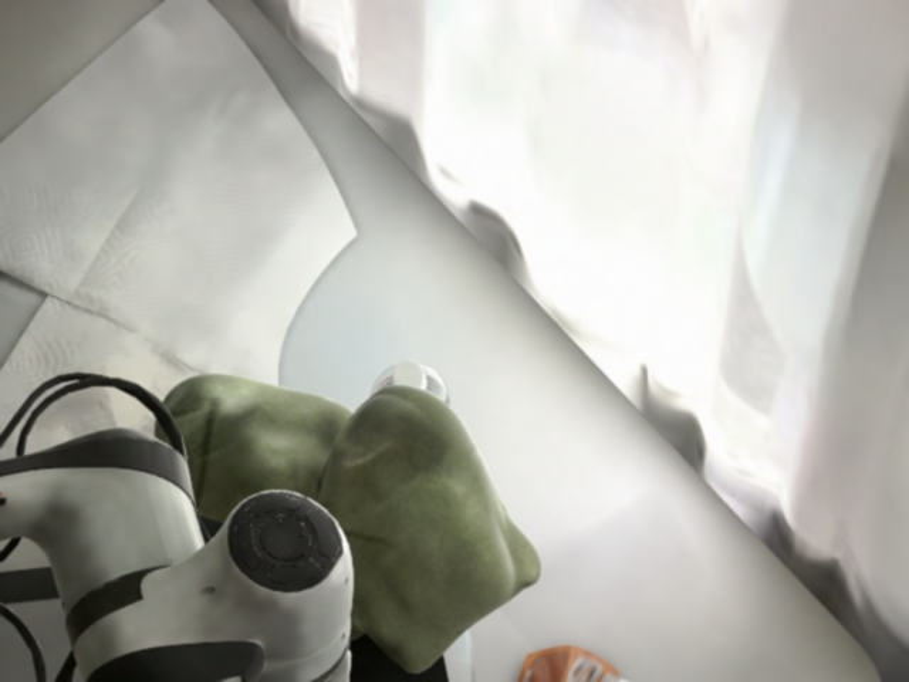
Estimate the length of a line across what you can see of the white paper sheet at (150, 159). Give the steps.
Physical size ≈ 29.3 cm
Opposite edges: (44, 103), (333, 257)
Apparent size = sqrt((333 - 44)^2 + (257 - 103)^2) = 327 px
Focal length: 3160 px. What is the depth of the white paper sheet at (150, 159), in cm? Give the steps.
Depth = focal length * physical size / apparent size = 3160 * 29.3 / 327 = 283.1 cm
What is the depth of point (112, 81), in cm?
276.1
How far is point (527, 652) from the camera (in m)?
2.528
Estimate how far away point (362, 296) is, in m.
2.674
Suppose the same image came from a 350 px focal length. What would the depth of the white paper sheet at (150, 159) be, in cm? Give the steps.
Depth = focal length * physical size / apparent size = 350 * 29.3 / 327 = 31.4 cm
